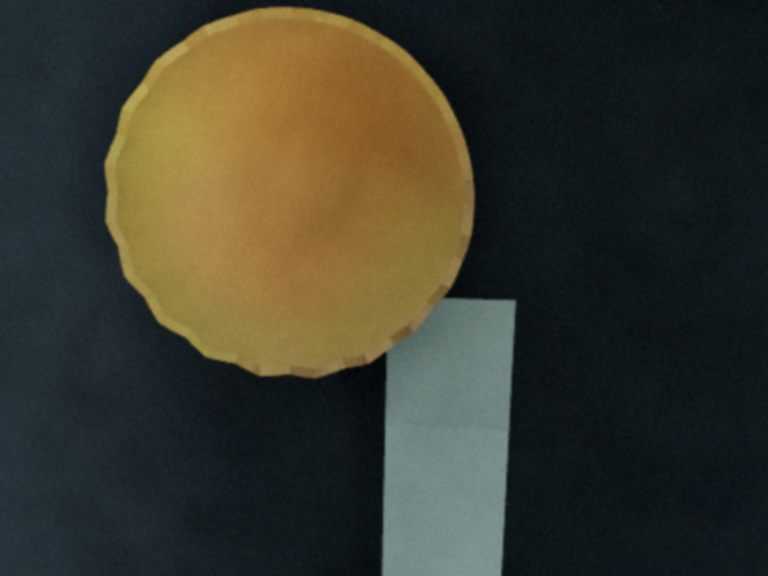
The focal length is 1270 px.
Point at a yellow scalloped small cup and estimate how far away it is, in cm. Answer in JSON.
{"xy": [340, 173], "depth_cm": 18.3}
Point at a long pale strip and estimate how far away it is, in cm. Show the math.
Position in the image: (437, 362)
Edges: (383, 514), (504, 519)
Span in pixels = √((504 − 383)² + (519 − 514)²) = 121 px
Real span ≈ 1.9 cm
Depth = focal length × real span / span in pixels = 1270 × 1.9 / 121 = 19.9 cm
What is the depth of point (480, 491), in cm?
19.2
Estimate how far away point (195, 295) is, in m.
0.174
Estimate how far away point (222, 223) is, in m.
0.181
